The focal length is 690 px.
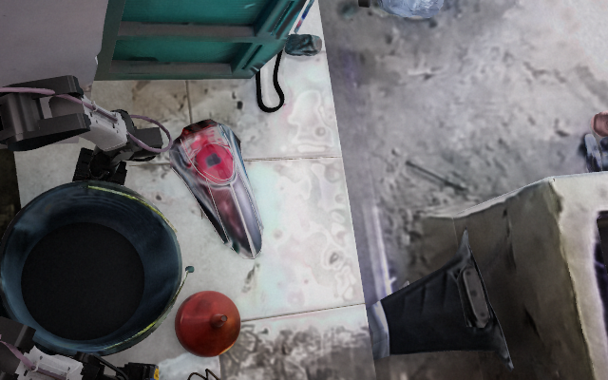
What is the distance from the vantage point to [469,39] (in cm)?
229.5

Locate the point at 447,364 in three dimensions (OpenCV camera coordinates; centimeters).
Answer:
(40.9, 49.6, 197.0)

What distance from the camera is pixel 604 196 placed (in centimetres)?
174.2

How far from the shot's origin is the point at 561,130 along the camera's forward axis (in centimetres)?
233.7

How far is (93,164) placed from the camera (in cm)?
140.5

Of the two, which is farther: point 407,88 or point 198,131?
point 407,88

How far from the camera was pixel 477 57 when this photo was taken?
2287 mm

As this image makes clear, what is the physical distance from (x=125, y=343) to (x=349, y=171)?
0.910 meters

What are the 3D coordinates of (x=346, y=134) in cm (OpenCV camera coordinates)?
(12.4, -16.4, 204.0)

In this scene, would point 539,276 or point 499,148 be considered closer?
point 539,276

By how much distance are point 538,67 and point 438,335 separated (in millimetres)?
1088

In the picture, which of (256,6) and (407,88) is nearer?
(256,6)

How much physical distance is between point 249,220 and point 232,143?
20.4 centimetres

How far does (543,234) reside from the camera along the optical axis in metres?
1.727

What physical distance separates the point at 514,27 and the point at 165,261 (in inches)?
61.04

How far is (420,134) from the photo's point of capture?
83.94 inches

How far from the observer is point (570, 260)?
5.433 ft
